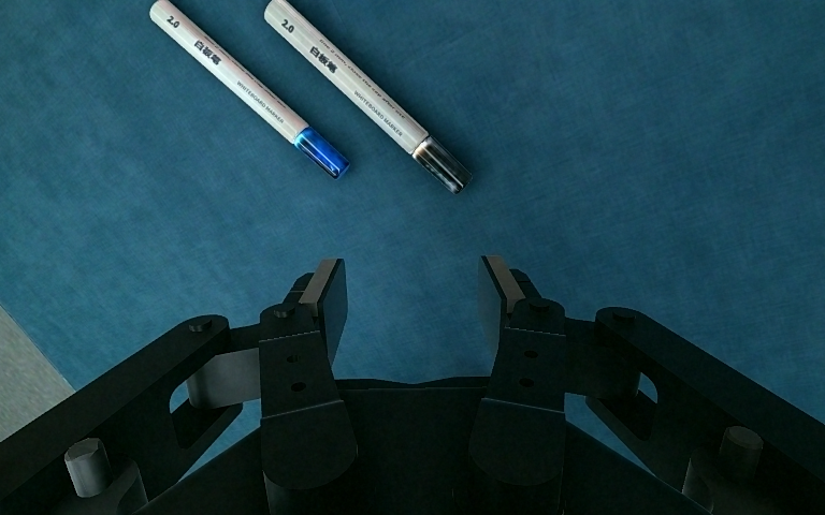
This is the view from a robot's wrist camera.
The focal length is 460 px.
(1) Which way, up or down in its own camera frame, should the end effector shift to point directly at the white marker seen at (292, 32)?
Solution: The gripper should go up.
(2) Test item: indicate whether the white marker seen at (292, 32) is located left or right of the gripper.
Solution: The white marker seen at (292, 32)? left.
(3) Robot self-check: advance 5 cm in gripper direction; still short of the surface at (790, 211)?
Solution: yep
(4) Tell me how the hand must move, in its own frame, to be at the surface at (754, 102).
Solution: That's 15.8 cm right, 5.7 cm up and 8.1 cm forward.
(5) For this frame, decide whether the end effector is aligned with the surface at (265, 171) to within 4 cm.
Solution: nope
(6) how much to nudge the hand left or right for the surface at (790, 211)
Solution: 18.7 cm right to line up with the surface at (790, 211).
(7) Would the gripper still be short of the white marker seen at (292, 32) after advancing 9 cm in the direction it points?
Solution: yep
